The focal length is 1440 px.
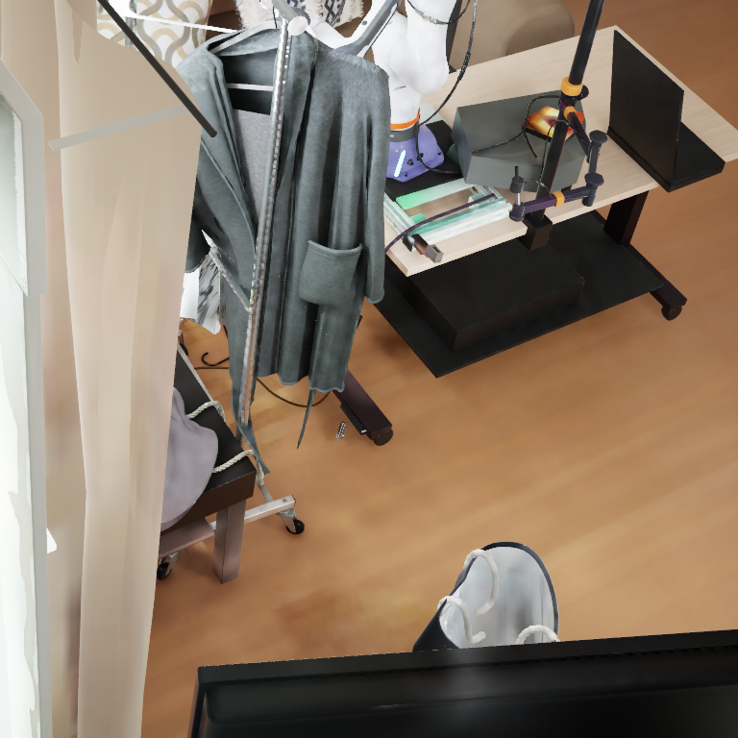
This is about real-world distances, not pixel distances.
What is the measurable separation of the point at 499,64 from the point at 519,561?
1521 millimetres

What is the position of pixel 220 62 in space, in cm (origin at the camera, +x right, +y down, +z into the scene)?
(-27.9, -57.6, 271.1)

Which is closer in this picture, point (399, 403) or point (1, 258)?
point (1, 258)

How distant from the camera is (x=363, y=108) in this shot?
274.1 centimetres

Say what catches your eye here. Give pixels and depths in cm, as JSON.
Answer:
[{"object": "laptop", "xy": [631, 105], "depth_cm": 377.0}, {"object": "clothes rack", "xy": [284, 43], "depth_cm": 259.9}]

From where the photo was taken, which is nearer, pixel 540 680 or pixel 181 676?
pixel 540 680

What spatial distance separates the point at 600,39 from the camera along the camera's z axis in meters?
4.280

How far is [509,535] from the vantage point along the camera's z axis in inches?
154.33

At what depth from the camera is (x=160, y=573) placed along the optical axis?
3625 mm

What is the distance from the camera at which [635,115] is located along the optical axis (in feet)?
12.405

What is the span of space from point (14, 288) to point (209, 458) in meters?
2.039

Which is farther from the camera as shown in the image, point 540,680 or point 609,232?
point 609,232

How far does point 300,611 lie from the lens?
12.006 feet

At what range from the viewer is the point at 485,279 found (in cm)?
425.4

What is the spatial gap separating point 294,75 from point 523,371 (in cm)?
184.6

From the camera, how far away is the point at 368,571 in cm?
377.3

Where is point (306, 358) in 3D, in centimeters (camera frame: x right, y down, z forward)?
(-14.2, -2.3, 324.3)

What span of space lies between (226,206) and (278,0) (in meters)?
0.539
